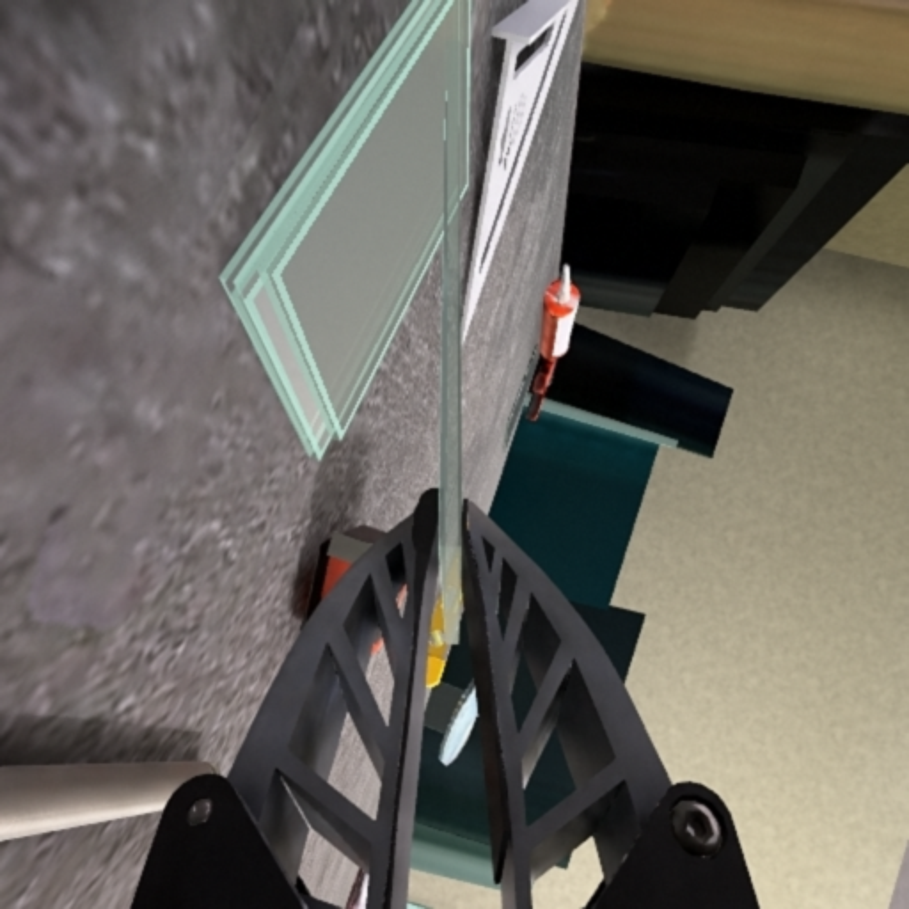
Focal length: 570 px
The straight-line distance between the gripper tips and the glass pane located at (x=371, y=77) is 144 millimeters.
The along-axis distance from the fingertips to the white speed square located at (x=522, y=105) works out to 317 millimeters.
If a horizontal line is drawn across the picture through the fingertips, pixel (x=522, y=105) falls above it.
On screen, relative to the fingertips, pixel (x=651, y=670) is lower.
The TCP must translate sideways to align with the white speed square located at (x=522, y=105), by 42 millimeters right.
